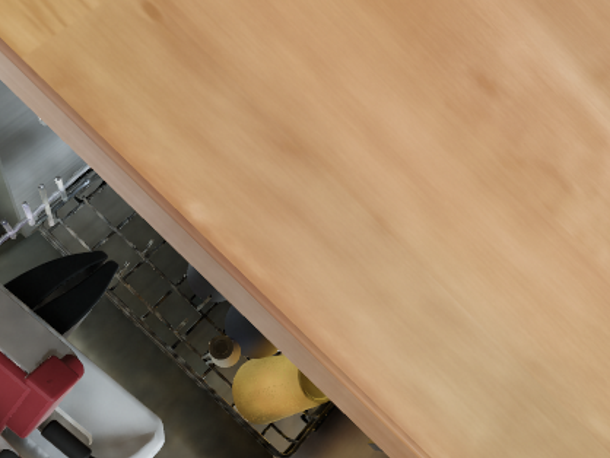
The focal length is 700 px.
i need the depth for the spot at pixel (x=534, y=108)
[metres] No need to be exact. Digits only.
0.25
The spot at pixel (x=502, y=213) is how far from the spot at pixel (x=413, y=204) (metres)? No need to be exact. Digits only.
0.03
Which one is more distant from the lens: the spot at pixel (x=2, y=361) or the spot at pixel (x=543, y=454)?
spot at pixel (x=2, y=361)
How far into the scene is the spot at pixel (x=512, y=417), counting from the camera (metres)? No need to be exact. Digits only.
0.22
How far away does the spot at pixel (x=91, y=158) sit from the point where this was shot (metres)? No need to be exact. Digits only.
0.22
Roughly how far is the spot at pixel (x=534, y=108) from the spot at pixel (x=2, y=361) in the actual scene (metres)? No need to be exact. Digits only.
0.23
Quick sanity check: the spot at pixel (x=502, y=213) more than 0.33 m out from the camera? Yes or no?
no
